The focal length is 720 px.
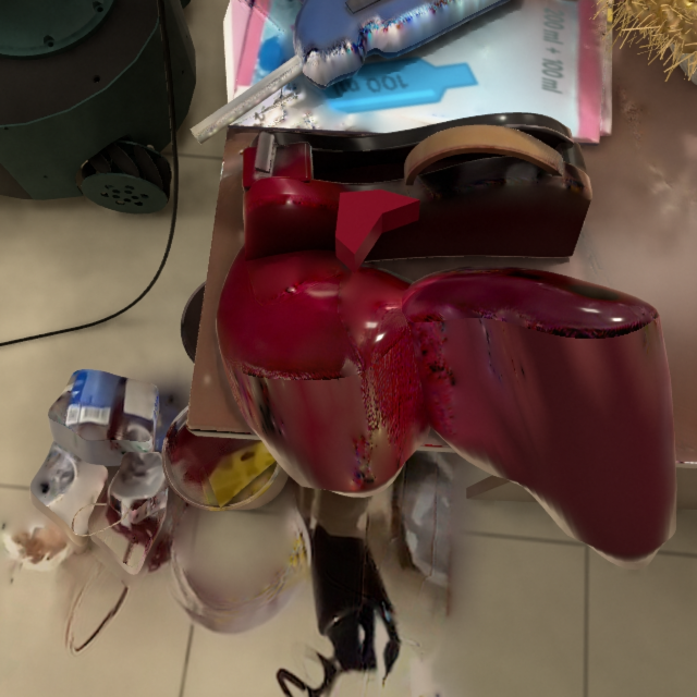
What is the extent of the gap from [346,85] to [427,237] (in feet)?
0.41

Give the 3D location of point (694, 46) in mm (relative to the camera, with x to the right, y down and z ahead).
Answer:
(198, -173, 410)

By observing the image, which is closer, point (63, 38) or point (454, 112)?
point (454, 112)

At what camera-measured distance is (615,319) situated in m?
0.34

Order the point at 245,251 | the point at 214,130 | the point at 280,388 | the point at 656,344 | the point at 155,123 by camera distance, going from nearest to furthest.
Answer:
the point at 656,344 → the point at 280,388 → the point at 245,251 → the point at 214,130 → the point at 155,123

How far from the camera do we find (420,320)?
0.38 metres

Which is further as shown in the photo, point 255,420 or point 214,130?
point 214,130

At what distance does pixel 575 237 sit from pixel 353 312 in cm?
14.3

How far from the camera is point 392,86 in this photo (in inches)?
18.41

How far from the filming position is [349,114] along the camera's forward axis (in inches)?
18.19

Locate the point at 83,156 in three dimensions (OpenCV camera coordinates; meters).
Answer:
(-0.405, -0.293, 1.092)

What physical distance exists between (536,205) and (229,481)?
2.139ft

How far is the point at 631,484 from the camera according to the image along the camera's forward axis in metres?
0.36

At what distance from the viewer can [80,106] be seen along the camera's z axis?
3.266 feet

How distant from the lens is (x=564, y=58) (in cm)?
47.4

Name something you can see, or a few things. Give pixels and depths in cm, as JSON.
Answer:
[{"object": "black tape dispenser", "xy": [476, 197], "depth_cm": 39.0}, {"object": "gold tinsel decoration", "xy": [655, 13], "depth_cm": 41.6}, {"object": "yellow pack", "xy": [242, 464], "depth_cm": 94.0}, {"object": "blue glue gun", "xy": [333, 54], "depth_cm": 43.8}]

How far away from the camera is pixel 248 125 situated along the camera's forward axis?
1.509 feet

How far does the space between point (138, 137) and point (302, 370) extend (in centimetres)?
88.7
